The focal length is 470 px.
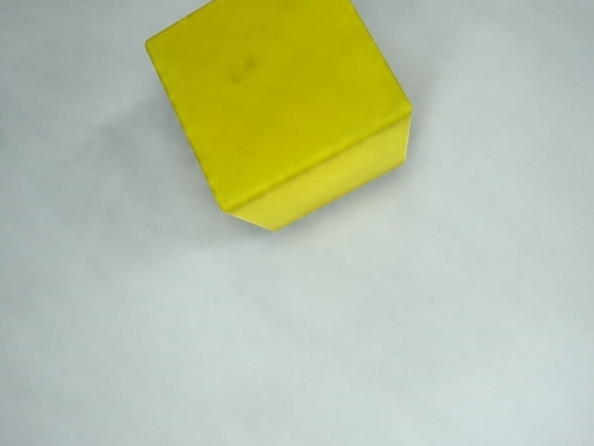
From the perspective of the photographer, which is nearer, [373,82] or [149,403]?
[373,82]

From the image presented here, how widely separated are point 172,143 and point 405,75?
0.083 meters

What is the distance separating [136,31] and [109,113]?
32mm

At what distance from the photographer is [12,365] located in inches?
6.67

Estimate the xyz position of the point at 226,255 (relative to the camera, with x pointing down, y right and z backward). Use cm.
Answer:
(1.1, -2.4, -15.9)

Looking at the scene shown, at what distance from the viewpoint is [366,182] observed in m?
0.149

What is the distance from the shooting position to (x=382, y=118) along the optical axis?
103 millimetres

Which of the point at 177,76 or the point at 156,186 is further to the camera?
the point at 156,186

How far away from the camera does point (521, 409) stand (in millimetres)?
137

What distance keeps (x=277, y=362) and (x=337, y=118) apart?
84 millimetres

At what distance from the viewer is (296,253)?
6.07 inches

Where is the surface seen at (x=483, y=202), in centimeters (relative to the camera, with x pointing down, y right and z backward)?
(-0.6, 5.7, -14.5)

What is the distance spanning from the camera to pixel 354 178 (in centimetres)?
13.7

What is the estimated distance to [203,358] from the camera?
156 millimetres

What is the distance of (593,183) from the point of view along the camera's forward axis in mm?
140

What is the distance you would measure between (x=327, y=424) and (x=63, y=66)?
0.525 ft

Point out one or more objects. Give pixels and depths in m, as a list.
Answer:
- yellow block [310, 120]: 0.106 m

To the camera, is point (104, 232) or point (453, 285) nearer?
point (453, 285)
